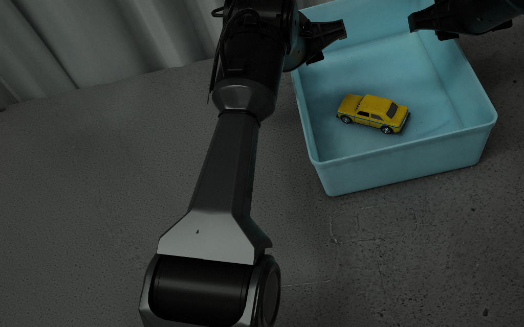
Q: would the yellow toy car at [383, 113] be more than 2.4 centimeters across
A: Yes.
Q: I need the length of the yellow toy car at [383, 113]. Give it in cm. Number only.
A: 10.3
